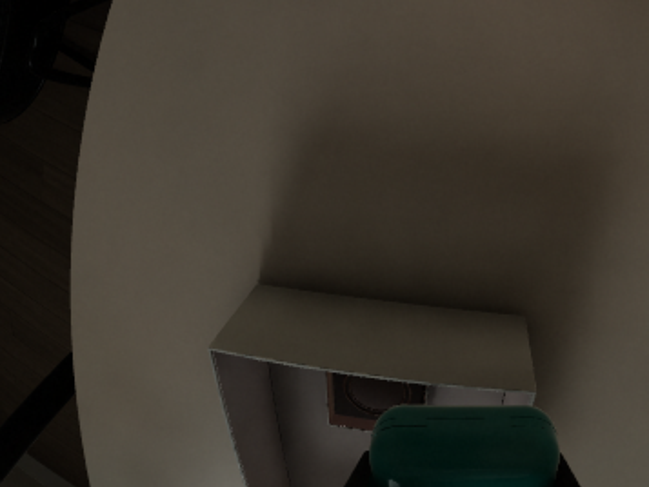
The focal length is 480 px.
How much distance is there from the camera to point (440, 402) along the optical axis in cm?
20.6

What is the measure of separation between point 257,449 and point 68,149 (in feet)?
3.94

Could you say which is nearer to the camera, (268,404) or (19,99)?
(268,404)

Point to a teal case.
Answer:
(471,478)

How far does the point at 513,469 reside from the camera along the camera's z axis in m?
0.08

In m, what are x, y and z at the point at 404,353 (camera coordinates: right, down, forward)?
(0.027, 0.038, 0.162)

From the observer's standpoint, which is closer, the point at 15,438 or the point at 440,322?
the point at 440,322

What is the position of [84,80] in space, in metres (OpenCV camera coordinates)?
(-0.475, -0.296, 0.821)

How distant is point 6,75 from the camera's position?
2.131 feet

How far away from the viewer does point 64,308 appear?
1.41 metres

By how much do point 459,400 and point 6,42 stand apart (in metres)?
0.78

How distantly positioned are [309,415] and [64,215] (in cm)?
126.9

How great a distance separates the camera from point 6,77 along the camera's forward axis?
65.3cm

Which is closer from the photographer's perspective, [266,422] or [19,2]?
[266,422]

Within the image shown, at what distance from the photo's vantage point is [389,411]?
0.10m

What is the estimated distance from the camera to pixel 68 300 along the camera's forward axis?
138.9 cm

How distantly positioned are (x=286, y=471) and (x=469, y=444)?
0.653 ft

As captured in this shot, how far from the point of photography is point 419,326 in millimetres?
177
